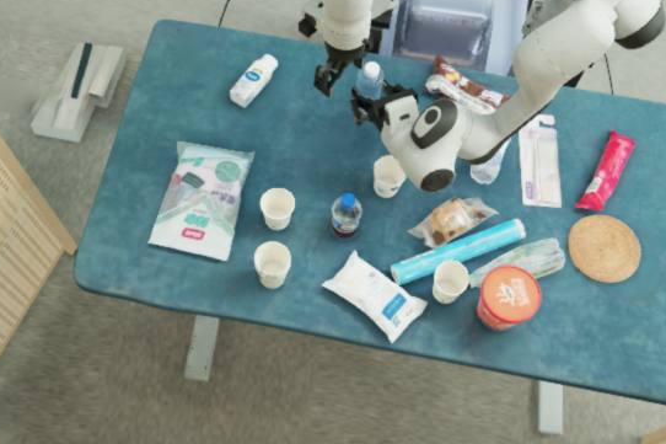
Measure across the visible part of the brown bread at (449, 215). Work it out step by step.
True size ~ 7.6 cm
Edges: (442, 204), (460, 234)
Apparent size = sqrt((460 - 442)**2 + (234 - 204)**2) = 35 px
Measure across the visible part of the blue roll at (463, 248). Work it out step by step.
True size ~ 30.7 cm
Edges: (393, 276), (523, 226)
Apparent size = sqrt((523 - 393)**2 + (276 - 226)**2) = 139 px
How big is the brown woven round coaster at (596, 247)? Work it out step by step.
True size ~ 15.9 cm
Edges: (567, 249), (640, 249)
Apparent size = 640 - 567 = 73 px
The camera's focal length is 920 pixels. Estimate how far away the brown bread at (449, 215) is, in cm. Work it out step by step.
Distance = focal length * true size / apparent size = 920 * 7.6 / 35 = 199.8 cm
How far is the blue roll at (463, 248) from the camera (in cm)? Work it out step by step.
Distance = focal length * true size / apparent size = 920 * 30.7 / 139 = 203.2 cm
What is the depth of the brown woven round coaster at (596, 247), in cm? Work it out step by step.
Distance = focal length * true size / apparent size = 920 * 15.9 / 73 = 200.4 cm
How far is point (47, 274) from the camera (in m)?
2.68
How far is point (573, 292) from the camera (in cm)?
194.7
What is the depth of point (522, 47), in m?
1.67
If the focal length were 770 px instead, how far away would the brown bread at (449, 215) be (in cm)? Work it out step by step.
Distance = focal length * true size / apparent size = 770 * 7.6 / 35 = 167.2 cm
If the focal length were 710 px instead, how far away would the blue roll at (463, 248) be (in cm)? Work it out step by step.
Distance = focal length * true size / apparent size = 710 * 30.7 / 139 = 156.8 cm
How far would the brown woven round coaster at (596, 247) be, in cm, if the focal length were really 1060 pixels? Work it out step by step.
Distance = focal length * true size / apparent size = 1060 * 15.9 / 73 = 230.9 cm
